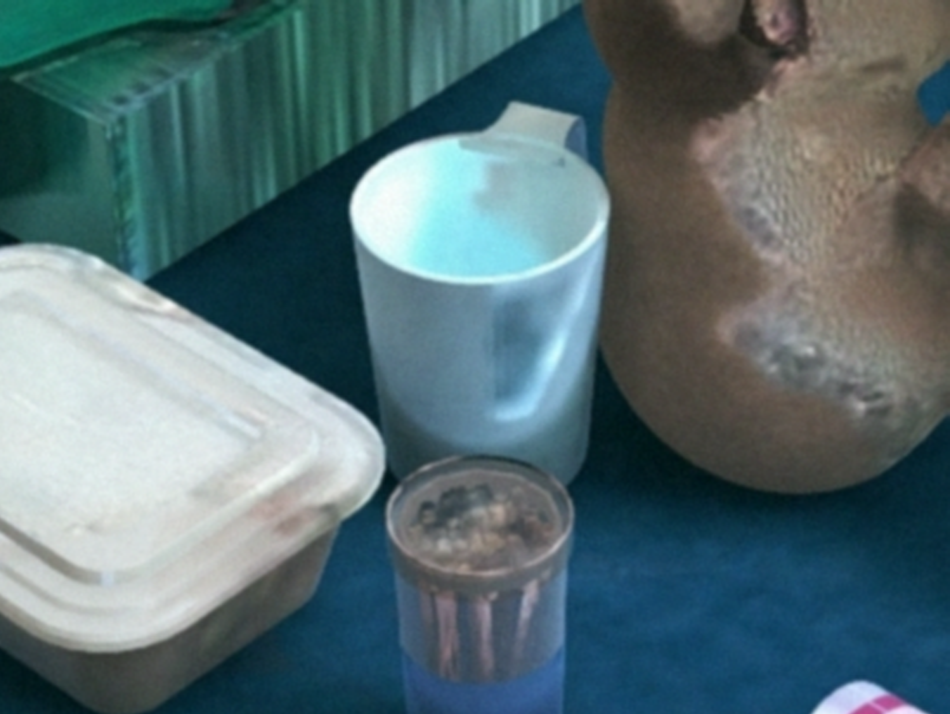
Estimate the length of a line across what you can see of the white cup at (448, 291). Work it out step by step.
True span ≈ 7.4 cm
Opposite edges: (362, 289), (602, 296)
Apparent span = sqrt((602 - 362)^2 + (296 - 289)^2) = 240 px
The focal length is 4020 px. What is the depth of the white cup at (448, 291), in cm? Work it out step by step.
Distance from the camera = focal length * true span / apparent span = 4020 * 7.4 / 240 = 124.0 cm
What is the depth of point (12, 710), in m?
1.22
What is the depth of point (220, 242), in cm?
139.7
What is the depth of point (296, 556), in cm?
120.9
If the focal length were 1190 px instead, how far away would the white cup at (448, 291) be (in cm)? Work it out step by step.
Distance from the camera = focal length * true span / apparent span = 1190 * 7.4 / 240 = 36.7 cm
